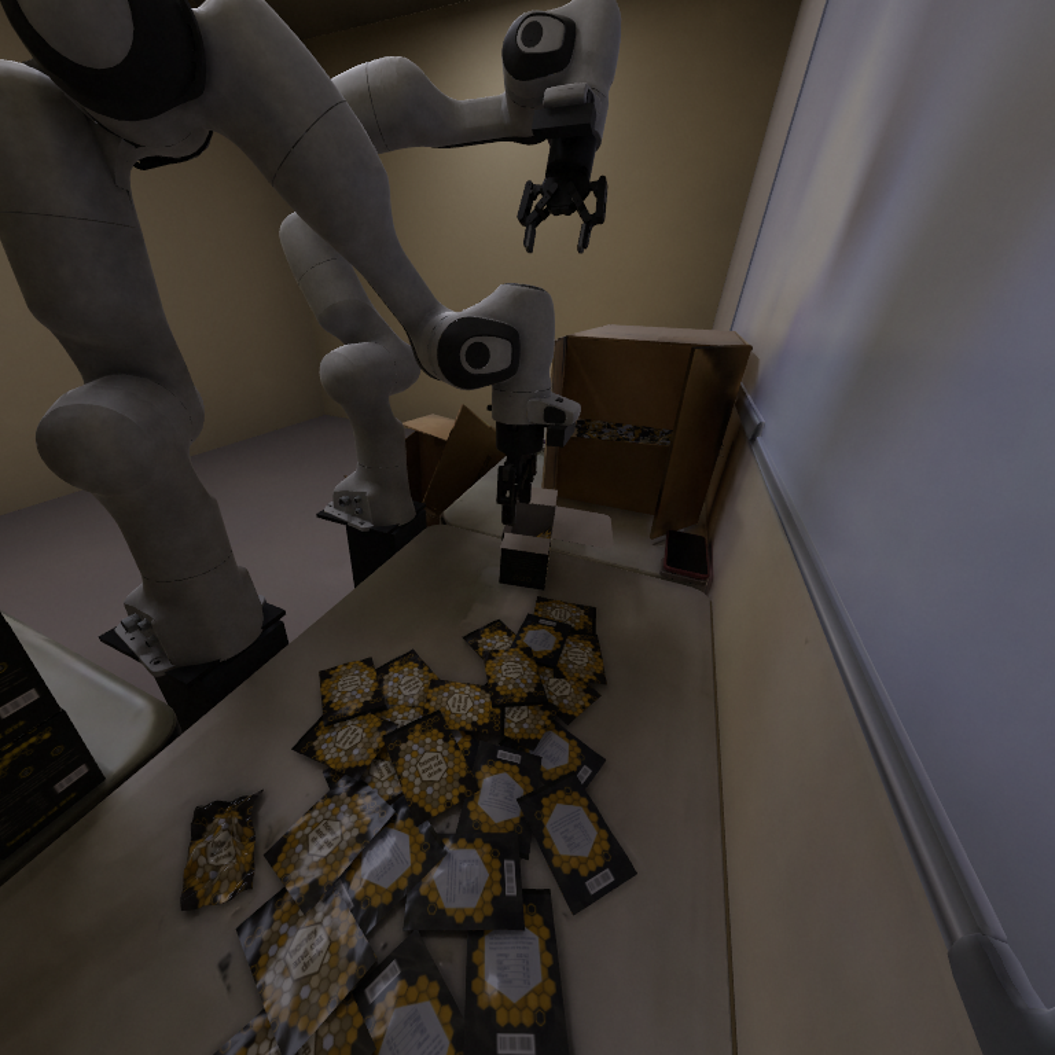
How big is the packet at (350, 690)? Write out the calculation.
True span ≈ 7.5 cm
Opposite edges: (321, 698), (378, 683)
Span in pixels = √((378 - 321)² + (698 - 683)²) = 59 px
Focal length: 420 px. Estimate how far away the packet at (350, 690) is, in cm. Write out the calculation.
Distance from the camera = focal length × true span / span in pixels = 420 × 7.5 / 59 = 53.4 cm
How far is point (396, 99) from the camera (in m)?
0.673
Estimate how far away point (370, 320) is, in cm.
82.7
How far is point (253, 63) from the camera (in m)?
0.360
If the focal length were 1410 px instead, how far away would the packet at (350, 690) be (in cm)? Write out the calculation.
Distance from the camera = focal length × true span / span in pixels = 1410 × 7.5 / 59 = 179.2 cm
